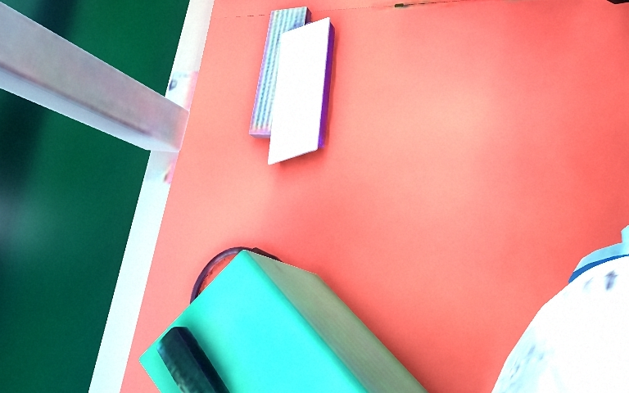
Find the depth of the spot at pixel column 91, row 173. In centimetres, please. Just the number. -> 43.3
Say the depth of the spot at pixel column 88, row 218. In centimetres, please. Just the number. -> 42.2
Guess how far the white flat block seen at column 303, row 70 is from the lens. In centimetres, please. Just the number. -> 32.5
need distance the spot at pixel column 110, row 159 to the white flat block seen at column 303, row 70
In centimetres, please. Just the number. -> 20.1
Which object has the greater depth, the spot at pixel column 611, row 291 or the spot at pixel column 325, row 119? -> spot at pixel column 325, row 119
If I drew a straight line from the spot at pixel column 88, row 218 to the spot at pixel column 325, row 119, how long would it be? In centimetres, please. Just the number. -> 23.0
What is the distance between the camera and the spot at pixel column 83, row 308? In centimetres, please. Just the number. -> 40.1
